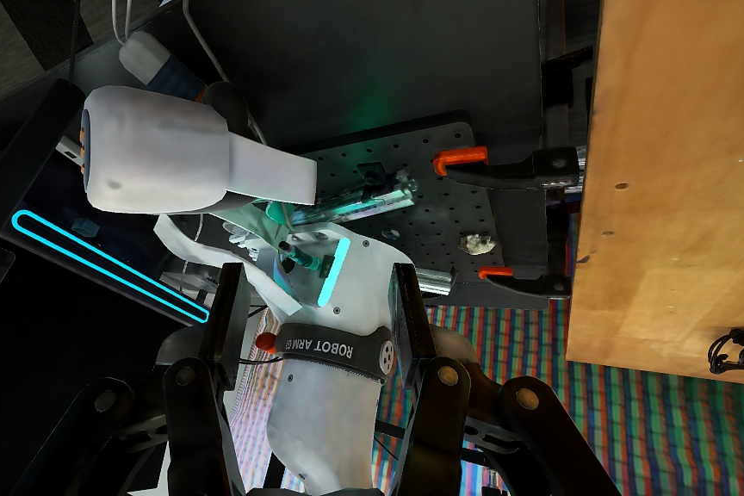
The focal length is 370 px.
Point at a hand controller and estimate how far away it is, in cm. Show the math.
Pixel: (160, 65)
Opposite edges: (131, 73), (163, 46)
Span in the image = √((163 − 131)² + (73 − 46)²) = 42 px
Real span ≈ 3.3 cm
Distance = focal length × real span / span in the image = 370 × 3.3 / 42 = 29.1 cm
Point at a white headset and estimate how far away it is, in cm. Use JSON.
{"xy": [131, 149], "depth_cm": 22.7}
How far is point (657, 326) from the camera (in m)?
0.547
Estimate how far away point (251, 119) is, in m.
0.311
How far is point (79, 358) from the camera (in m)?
0.508
